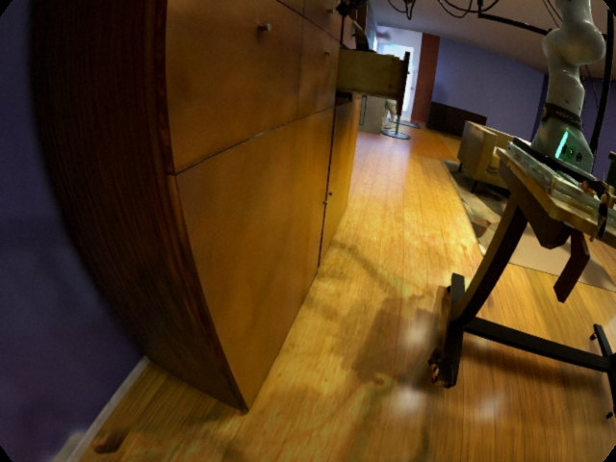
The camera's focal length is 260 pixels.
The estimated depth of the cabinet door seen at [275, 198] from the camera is 51.2 centimetres.
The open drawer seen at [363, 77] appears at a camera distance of 75.6 centimetres.
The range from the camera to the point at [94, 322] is 50.6 centimetres.
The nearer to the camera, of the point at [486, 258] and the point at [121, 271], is the point at [121, 271].
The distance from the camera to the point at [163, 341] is 50.3 centimetres.
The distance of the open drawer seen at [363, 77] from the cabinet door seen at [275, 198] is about 57.5 centimetres.
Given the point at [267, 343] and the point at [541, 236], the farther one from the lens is the point at [267, 343].
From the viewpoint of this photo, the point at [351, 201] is 181.7 centimetres away.
